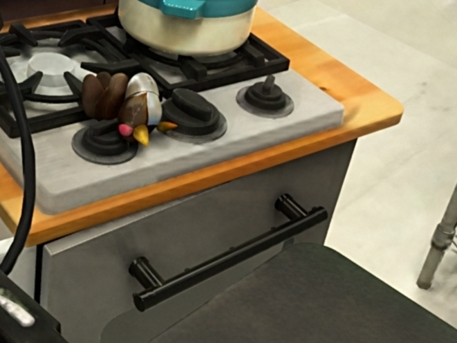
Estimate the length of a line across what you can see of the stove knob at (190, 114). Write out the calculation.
Actual size: about 4.8 cm
Endpoints: (164, 101), (218, 128)
Size in the image = sqrt((218 - 164)^2 + (128 - 101)^2) = 60 px
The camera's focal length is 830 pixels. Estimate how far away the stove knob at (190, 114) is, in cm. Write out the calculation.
Depth = focal length * actual size / size in the image = 830 * 4.8 / 60 = 66.4 cm
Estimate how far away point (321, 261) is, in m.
0.363
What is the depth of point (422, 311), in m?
0.346
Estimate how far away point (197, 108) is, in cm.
64.3
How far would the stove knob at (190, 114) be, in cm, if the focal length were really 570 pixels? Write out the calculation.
Depth = focal length * actual size / size in the image = 570 * 4.8 / 60 = 45.6 cm
